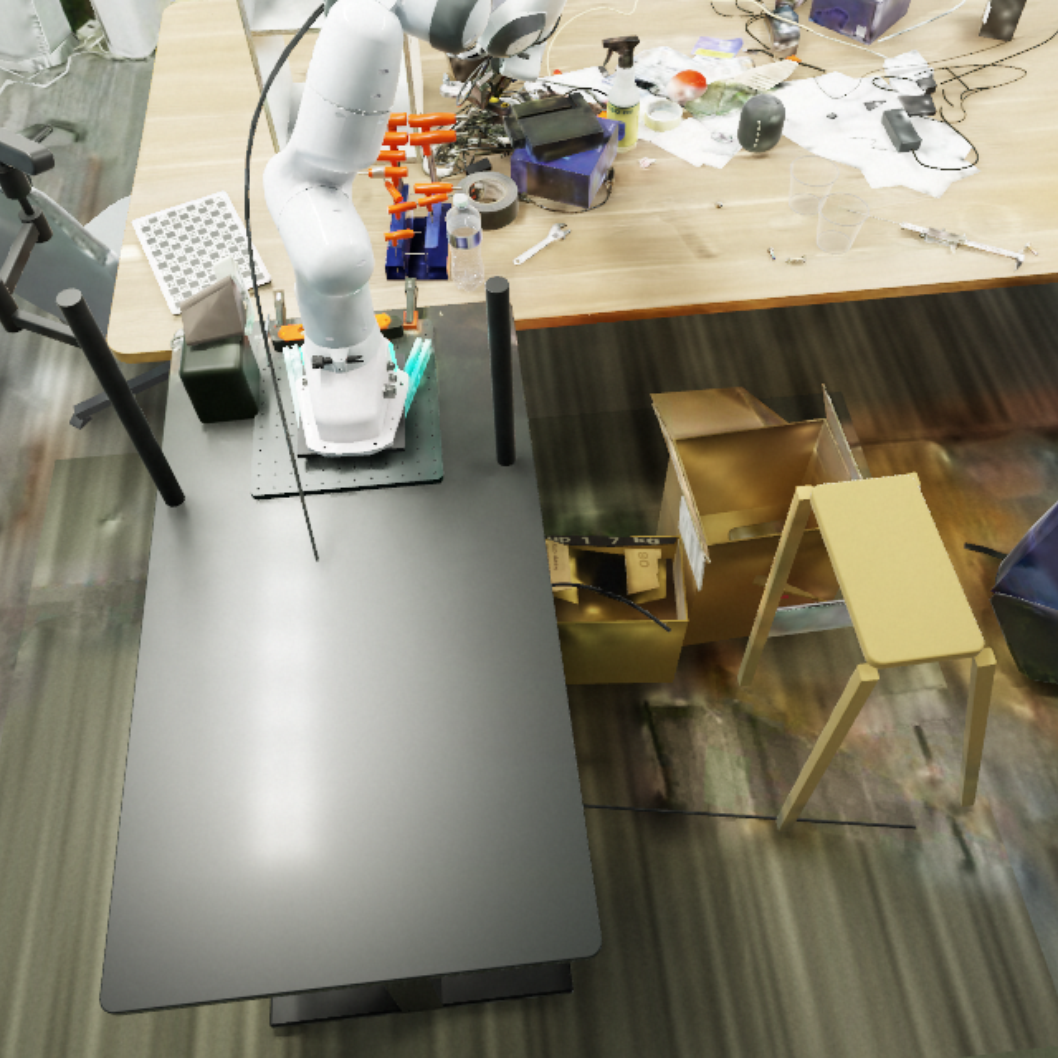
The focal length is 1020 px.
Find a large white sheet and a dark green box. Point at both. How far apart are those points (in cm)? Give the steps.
Large white sheet: pixel (857, 121), depth ≈ 227.7 cm
Dark green box: pixel (210, 377), depth ≈ 161.5 cm
Gap in the image plane ≈ 140.3 cm
Depth gap = 227.7 − 161.5 = 66.2 cm
Straight-line distance = √(gap in the image plane² + depth gap²) = √(140.3² + 66.2²) = 155.1 cm
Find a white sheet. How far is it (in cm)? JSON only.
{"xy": [678, 142], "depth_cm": 224.4}
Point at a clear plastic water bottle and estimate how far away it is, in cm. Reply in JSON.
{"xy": [470, 278], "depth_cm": 196.6}
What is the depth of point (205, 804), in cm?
135.0
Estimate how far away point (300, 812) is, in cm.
134.2
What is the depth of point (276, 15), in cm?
198.3
